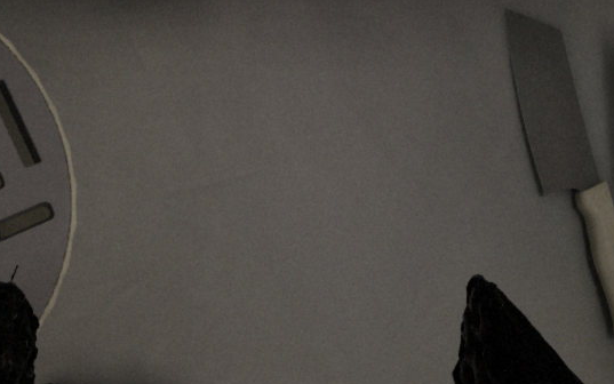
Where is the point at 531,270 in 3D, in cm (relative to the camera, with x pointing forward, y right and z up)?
(59.4, 17.4, -6.1)

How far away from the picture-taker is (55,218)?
0.226 metres

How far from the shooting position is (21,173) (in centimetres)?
22.3

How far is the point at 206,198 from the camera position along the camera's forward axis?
1.539 ft

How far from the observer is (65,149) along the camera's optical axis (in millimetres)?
231

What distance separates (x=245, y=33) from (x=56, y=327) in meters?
0.227

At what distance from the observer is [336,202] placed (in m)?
0.516

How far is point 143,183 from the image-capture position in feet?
1.477

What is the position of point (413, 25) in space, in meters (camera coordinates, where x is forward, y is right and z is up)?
(0.578, 0.082, 0.128)

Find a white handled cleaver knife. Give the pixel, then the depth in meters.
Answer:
(574, 154), 0.628 meters

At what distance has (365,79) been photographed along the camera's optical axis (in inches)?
21.51

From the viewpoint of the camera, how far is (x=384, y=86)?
0.554 m

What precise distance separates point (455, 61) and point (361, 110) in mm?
104

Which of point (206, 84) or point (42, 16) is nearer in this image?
point (42, 16)

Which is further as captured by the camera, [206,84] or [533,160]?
[533,160]

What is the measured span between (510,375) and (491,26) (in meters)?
0.560

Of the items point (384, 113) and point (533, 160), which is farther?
point (533, 160)

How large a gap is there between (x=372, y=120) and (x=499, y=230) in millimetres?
136
